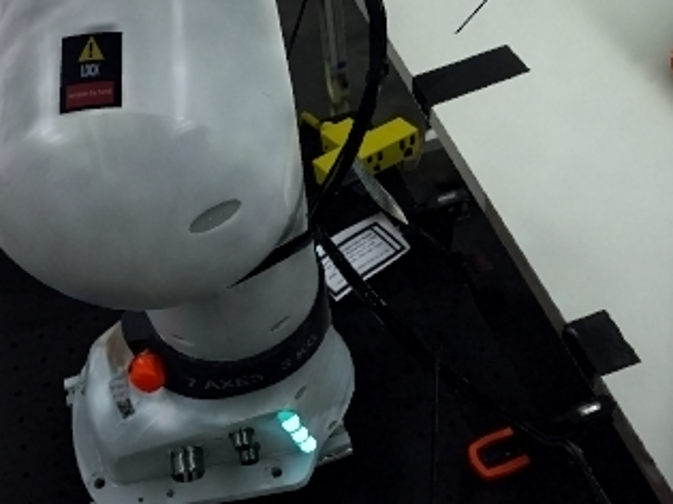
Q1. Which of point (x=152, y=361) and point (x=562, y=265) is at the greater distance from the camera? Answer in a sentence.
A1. Depth comparison of point (x=152, y=361) and point (x=562, y=265): the farther is point (x=562, y=265).

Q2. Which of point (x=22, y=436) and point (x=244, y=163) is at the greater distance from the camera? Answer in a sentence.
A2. Depth comparison of point (x=22, y=436) and point (x=244, y=163): the farther is point (x=22, y=436).

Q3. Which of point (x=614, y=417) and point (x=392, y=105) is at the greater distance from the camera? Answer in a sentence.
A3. Depth comparison of point (x=614, y=417) and point (x=392, y=105): the farther is point (x=392, y=105).

